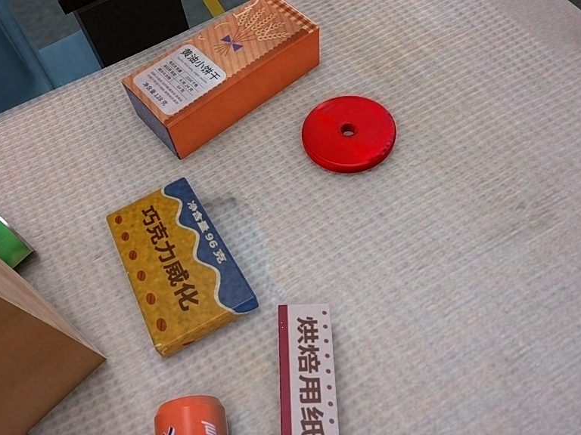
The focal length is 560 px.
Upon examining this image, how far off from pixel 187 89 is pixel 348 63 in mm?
189

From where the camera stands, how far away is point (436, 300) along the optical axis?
478mm

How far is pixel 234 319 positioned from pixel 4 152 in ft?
1.12

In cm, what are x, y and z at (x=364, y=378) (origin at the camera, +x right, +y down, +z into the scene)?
(5.9, 12.9, 45.0)

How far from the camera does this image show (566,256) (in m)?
0.49

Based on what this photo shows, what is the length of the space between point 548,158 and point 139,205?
1.292 feet

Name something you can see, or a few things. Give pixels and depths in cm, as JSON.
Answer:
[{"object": "orange cookie box", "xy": [248, 53], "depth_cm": 57.5}, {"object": "long white box", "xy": [315, 347], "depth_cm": 42.5}, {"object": "red round disc", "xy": [327, 134], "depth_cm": 56.4}]

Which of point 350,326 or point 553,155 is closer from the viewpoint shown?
point 350,326

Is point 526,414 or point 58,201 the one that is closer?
point 526,414

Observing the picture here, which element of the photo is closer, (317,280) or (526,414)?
(526,414)

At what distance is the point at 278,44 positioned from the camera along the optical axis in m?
0.58

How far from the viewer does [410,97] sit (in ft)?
1.96

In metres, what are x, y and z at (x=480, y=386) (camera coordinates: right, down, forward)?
(0.147, 0.131, 0.439)

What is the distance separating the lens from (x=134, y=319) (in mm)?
495

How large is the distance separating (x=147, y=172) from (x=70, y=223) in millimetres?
93

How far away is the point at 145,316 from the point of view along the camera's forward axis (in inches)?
18.53

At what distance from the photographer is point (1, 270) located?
1.299 ft

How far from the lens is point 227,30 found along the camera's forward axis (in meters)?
0.60
